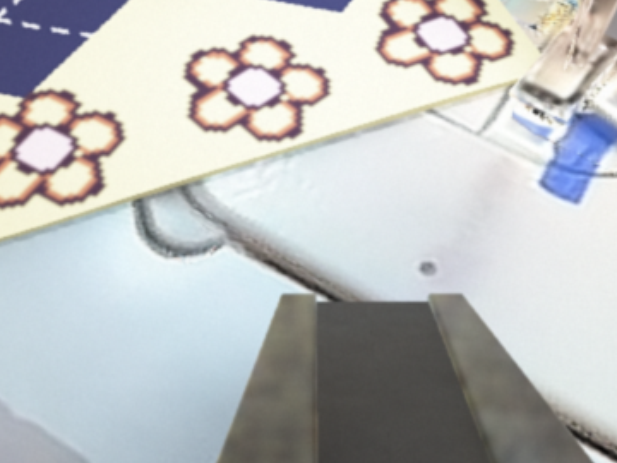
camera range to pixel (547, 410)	9.1 cm.
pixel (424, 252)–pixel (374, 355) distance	12.0 cm.
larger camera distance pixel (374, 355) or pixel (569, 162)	Pixel (569, 162).
